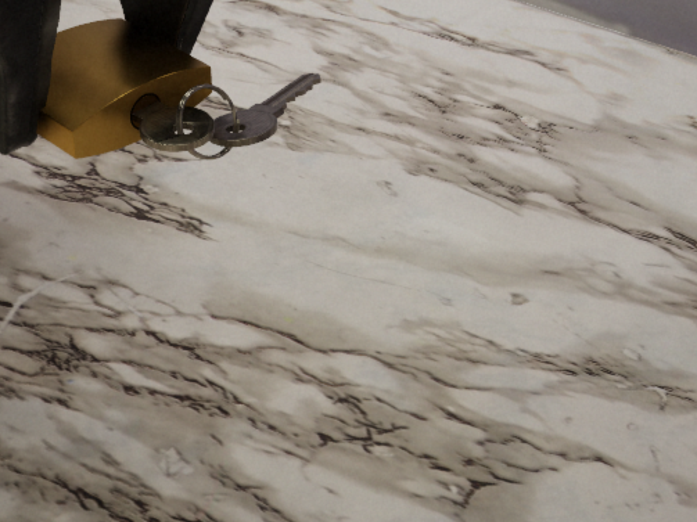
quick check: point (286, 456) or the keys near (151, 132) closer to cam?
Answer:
The keys near (151, 132).
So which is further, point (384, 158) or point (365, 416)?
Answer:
Point (384, 158).
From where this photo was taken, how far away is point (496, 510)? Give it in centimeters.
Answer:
Around 34.1 centimeters.
